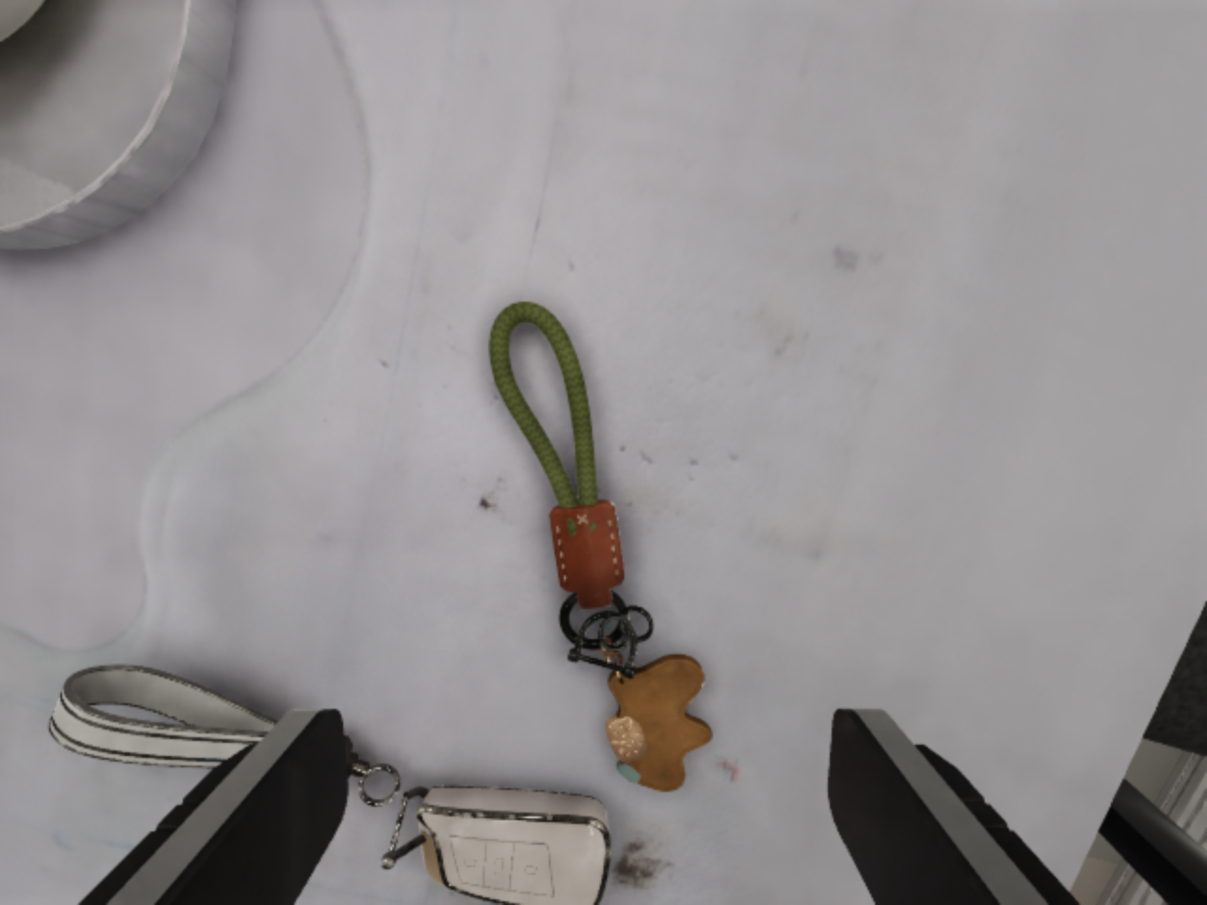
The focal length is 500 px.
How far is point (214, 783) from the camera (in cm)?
7.2
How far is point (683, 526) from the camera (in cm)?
17.4
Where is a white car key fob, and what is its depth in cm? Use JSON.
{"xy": [562, 839], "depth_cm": 17.6}
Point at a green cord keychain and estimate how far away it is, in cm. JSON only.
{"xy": [642, 749], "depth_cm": 18.2}
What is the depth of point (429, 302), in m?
0.163
